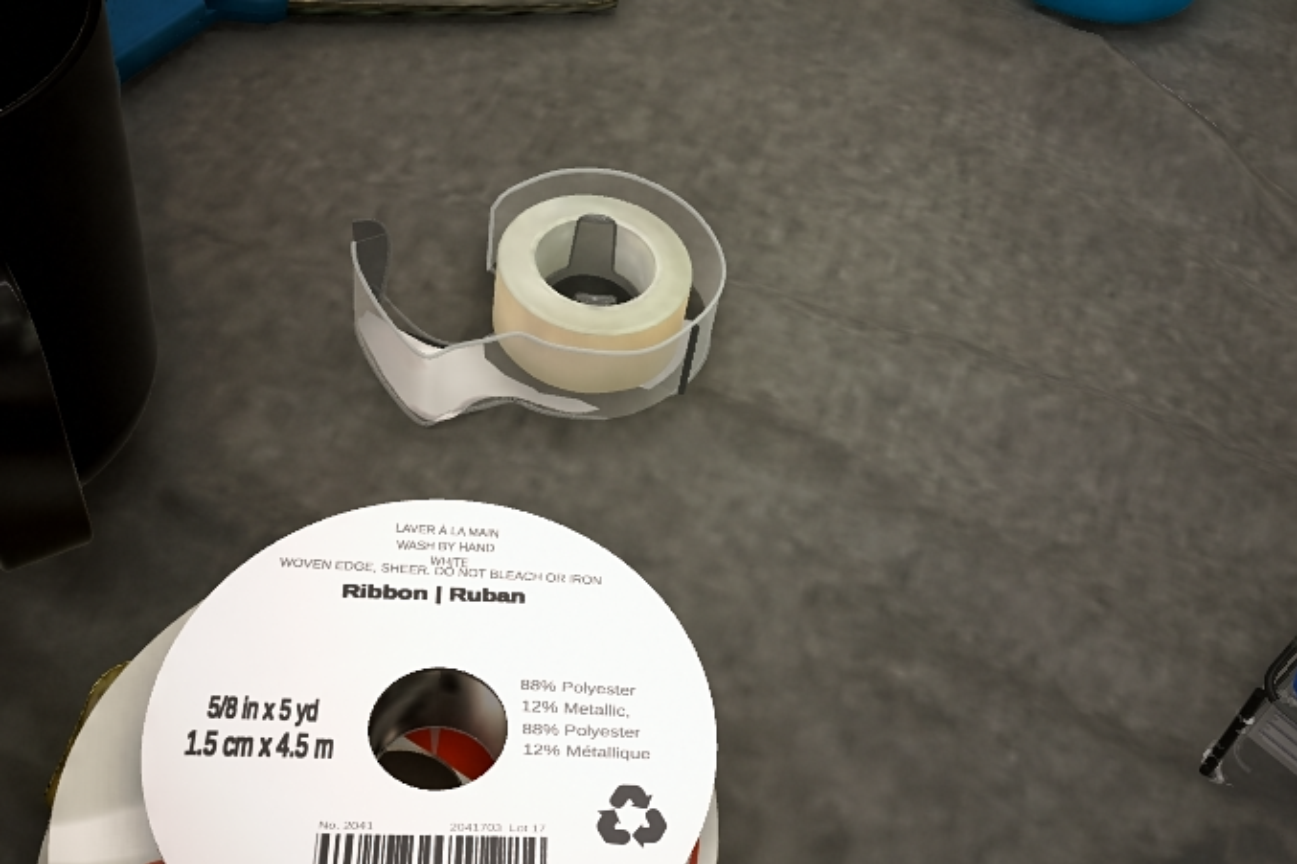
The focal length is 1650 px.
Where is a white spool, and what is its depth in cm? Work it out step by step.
Location: (307, 621)
Edge pixels: (147, 709), (714, 709)
Span in pixels = 714 − 147 = 567 px
Physical span ≈ 8.1 cm
Distance from the camera = focal length × physical span ÷ span in pixels = 1650 × 8.1 ÷ 567 = 23.6 cm
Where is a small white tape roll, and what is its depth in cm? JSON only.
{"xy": [543, 359], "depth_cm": 34.9}
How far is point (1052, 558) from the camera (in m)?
0.361
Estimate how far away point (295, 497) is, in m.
0.340
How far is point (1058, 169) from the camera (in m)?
0.446
